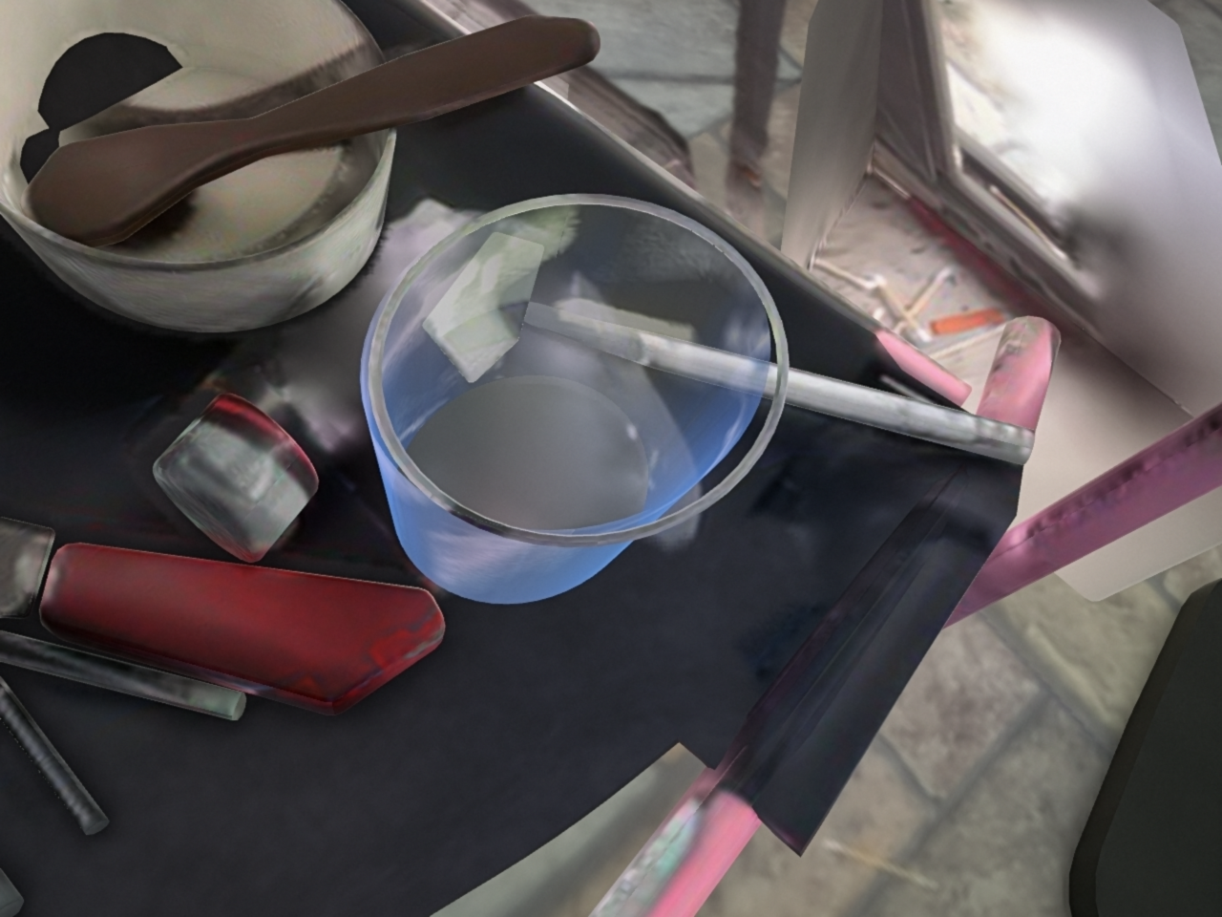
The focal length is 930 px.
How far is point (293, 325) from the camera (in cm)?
28.3
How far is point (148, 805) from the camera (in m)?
0.220
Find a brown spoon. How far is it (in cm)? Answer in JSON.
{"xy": [104, 170], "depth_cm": 25.9}
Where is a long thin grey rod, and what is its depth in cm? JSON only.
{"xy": [806, 389], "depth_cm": 28.1}
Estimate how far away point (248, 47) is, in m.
0.309
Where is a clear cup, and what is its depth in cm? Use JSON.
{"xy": [541, 358], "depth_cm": 27.9}
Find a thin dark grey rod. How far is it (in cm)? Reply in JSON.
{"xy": [33, 740], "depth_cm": 21.3}
